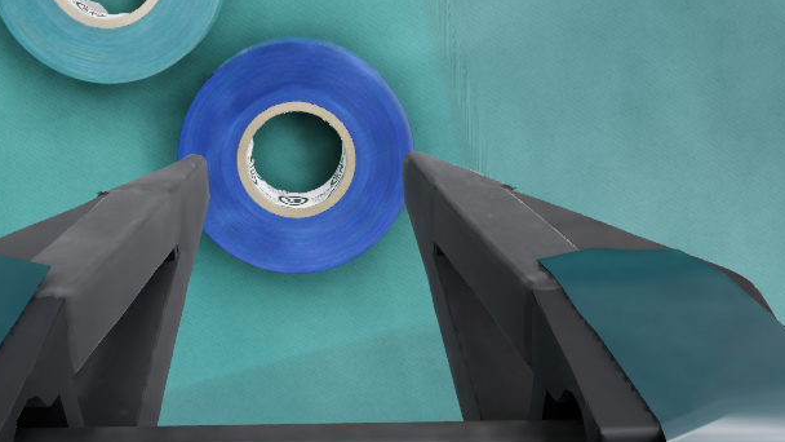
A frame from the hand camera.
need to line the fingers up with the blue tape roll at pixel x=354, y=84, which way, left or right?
right
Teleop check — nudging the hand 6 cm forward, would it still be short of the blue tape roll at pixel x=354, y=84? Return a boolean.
true
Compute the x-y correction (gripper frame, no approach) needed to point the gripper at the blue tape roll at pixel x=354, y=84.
right 1.6 cm; down 2.5 cm
